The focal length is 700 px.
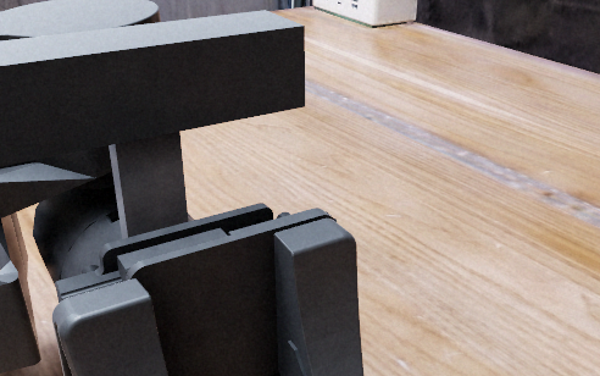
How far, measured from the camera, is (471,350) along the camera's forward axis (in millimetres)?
314

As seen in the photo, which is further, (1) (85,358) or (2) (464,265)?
(2) (464,265)

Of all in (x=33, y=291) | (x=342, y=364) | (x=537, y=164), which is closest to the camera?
(x=342, y=364)

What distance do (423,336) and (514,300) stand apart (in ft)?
0.188

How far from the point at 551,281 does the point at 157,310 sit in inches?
9.79

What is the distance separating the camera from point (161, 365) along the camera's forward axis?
6.70 inches

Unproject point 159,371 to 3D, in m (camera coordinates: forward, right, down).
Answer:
(0.170, -0.034, 0.044)

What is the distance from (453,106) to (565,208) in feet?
0.637

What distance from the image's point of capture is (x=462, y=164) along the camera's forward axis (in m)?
0.499

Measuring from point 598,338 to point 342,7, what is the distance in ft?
2.192

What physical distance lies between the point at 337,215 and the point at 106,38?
0.256 metres

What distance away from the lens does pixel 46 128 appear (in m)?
0.180

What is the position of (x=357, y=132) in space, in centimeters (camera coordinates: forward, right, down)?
(55.4, 4.6, -4.4)

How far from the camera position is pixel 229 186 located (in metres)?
0.467

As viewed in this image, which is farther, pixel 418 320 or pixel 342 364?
pixel 418 320

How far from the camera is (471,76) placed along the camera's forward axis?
69.1cm

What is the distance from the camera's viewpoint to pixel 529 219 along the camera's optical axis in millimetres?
425

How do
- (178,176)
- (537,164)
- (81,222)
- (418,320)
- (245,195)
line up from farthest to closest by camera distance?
(537,164), (245,195), (418,320), (81,222), (178,176)

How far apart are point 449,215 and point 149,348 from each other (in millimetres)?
292

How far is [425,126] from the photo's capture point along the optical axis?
567 millimetres

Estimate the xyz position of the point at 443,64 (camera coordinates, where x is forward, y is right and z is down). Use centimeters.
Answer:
(72.9, 15.1, -13.0)

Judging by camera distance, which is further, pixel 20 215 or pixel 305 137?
pixel 305 137

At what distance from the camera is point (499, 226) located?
1.368ft
